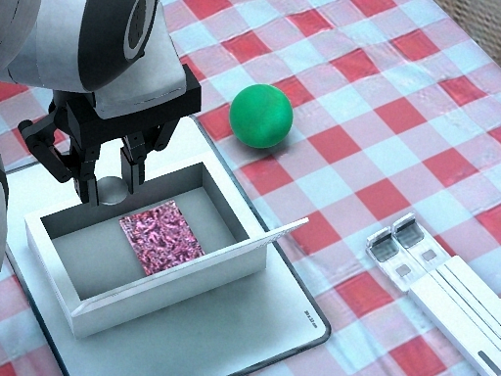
- the small white disc camera range: 1042 mm
- the green ball grasp width: 62 mm
- the white folding stand depth estimate: 1145 mm
